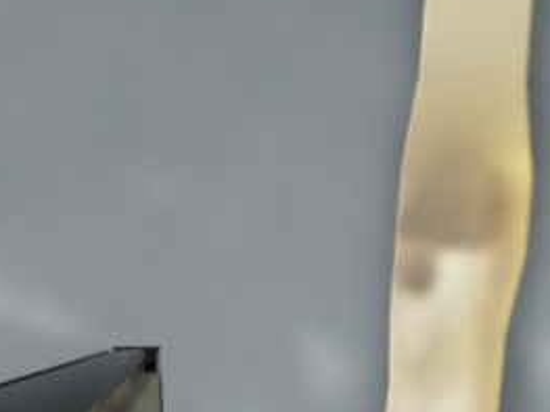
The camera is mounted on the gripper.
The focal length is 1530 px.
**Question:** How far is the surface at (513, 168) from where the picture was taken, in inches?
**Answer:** I'd estimate 5.8 inches.

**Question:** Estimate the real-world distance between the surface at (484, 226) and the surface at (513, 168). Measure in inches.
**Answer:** Just about 0.3 inches.

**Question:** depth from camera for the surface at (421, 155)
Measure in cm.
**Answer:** About 14.7 centimeters.

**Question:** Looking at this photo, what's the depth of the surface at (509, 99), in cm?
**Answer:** The camera is 14.4 centimeters from the surface at (509, 99).

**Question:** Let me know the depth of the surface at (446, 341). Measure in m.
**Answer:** About 0.155 meters.

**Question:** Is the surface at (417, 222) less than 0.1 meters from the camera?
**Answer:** No

